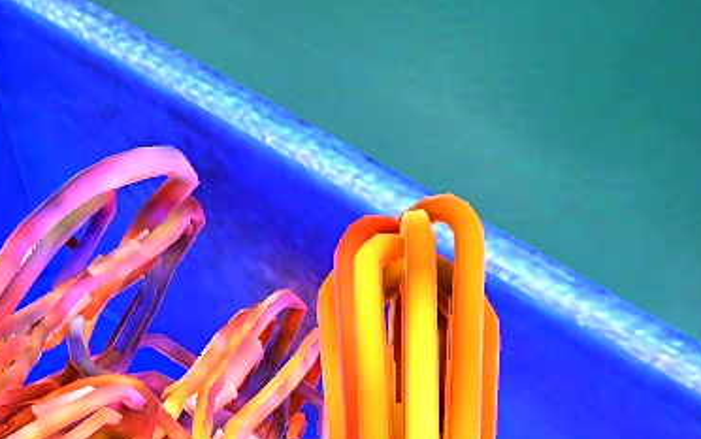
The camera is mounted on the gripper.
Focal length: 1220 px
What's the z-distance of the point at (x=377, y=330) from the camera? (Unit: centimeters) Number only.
18.3
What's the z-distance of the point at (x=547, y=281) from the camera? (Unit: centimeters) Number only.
32.4
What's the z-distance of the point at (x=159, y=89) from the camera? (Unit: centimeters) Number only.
37.2
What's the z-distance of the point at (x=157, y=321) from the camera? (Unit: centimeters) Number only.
46.6
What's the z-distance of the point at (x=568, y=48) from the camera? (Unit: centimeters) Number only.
61.1
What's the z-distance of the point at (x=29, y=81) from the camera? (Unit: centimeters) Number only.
41.7
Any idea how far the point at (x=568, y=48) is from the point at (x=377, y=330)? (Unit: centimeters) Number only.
45.2
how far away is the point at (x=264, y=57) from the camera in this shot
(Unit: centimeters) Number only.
59.8
